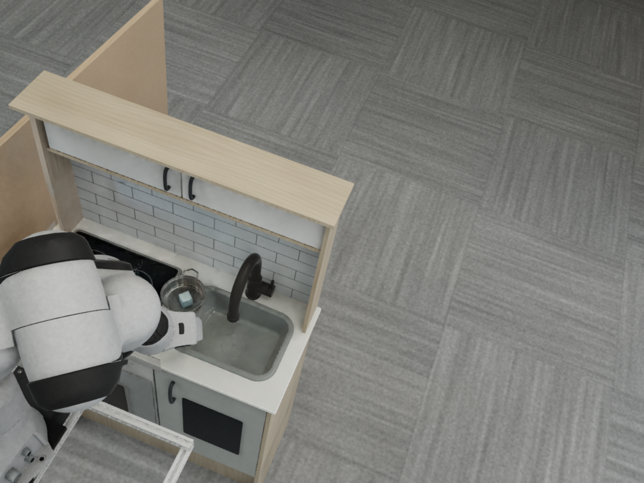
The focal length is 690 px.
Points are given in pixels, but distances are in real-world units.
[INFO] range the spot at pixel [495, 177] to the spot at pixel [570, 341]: 0.79 meters
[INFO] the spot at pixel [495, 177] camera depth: 2.94 meters
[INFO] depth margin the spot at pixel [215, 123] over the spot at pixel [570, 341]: 0.42 meters
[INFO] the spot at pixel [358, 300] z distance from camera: 2.46 meters
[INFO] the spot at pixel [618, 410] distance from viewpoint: 2.34 meters
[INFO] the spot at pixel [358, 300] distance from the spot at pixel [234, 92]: 1.15 meters
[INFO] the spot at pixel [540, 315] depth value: 2.53 meters
